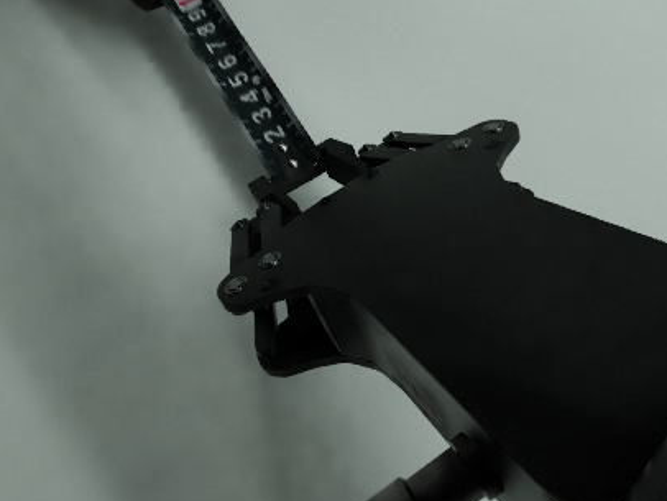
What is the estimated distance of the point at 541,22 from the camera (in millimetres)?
247

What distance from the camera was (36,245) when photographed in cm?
19.6

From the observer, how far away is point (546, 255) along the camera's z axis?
85 mm

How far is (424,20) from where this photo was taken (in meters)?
0.242

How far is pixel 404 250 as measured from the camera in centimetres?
10.1

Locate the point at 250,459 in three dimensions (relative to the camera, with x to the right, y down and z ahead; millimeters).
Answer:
(-31, 75, 184)

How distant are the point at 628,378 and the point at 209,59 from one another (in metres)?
0.183

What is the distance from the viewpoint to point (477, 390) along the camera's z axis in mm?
70

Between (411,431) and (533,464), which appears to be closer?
(533,464)

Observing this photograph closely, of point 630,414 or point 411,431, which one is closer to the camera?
point 630,414

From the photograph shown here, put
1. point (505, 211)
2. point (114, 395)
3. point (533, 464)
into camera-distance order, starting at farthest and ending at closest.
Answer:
point (114, 395) > point (505, 211) > point (533, 464)

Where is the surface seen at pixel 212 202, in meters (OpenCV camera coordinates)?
(-0.054, -0.022, 0.207)

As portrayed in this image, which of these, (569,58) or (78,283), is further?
(569,58)

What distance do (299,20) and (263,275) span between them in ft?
0.574

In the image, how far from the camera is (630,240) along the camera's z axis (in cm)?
8.0

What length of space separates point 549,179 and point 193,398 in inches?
7.11

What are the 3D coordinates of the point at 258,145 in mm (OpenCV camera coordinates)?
(-30, -42, 182)

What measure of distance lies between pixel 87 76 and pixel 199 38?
0.219 feet

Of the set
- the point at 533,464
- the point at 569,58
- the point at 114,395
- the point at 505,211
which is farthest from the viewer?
the point at 569,58

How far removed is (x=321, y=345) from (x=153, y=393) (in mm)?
98

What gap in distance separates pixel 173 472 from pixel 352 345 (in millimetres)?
110

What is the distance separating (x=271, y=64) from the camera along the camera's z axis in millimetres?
228

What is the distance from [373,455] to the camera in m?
0.188
